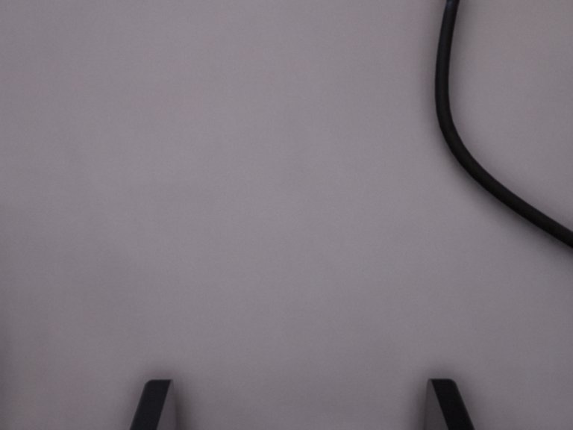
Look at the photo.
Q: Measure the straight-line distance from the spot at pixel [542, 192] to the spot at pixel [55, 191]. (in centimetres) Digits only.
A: 12.8
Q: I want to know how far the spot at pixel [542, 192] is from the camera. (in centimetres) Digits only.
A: 16.8
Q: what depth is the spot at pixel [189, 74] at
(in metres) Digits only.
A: 0.173
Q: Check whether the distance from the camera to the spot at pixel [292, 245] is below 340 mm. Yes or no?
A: yes
